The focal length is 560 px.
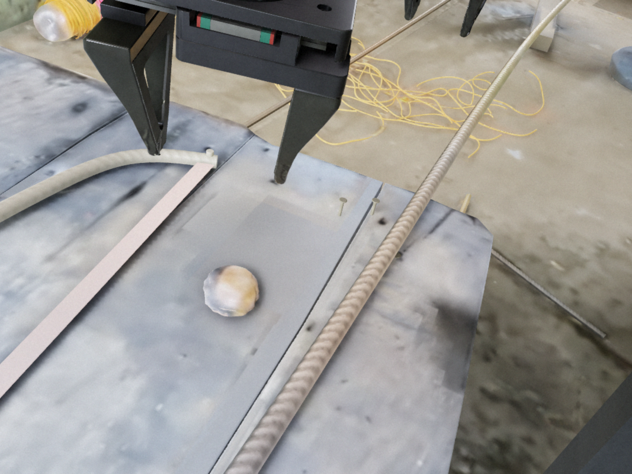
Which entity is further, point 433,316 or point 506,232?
point 506,232

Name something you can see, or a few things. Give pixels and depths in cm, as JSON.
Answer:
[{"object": "thin ribbed rod", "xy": [567, 308], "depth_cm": 114.2}, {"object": "long ribbed rod", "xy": [263, 435], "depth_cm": 26.8}]

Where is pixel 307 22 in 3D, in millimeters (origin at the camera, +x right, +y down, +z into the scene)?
(-3, -78, 204)

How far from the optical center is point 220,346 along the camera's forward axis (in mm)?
321

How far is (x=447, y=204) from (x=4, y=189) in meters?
1.106

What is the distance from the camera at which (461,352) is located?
13.67 inches

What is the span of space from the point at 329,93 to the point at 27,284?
0.736 feet

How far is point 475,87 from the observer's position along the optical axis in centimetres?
187.4

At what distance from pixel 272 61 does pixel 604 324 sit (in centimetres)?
113.8

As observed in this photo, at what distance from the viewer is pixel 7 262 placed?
34.2 centimetres

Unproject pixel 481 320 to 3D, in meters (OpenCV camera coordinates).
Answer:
(0.325, 0.165, 1.100)

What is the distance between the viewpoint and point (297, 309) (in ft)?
1.158

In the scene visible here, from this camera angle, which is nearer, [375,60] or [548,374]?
[548,374]

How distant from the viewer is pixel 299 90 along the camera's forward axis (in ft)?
0.735

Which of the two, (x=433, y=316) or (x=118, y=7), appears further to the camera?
(x=433, y=316)

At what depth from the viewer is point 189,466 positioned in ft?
0.870

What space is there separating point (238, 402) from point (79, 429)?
7.8 centimetres

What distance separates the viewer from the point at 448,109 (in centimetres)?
171.7
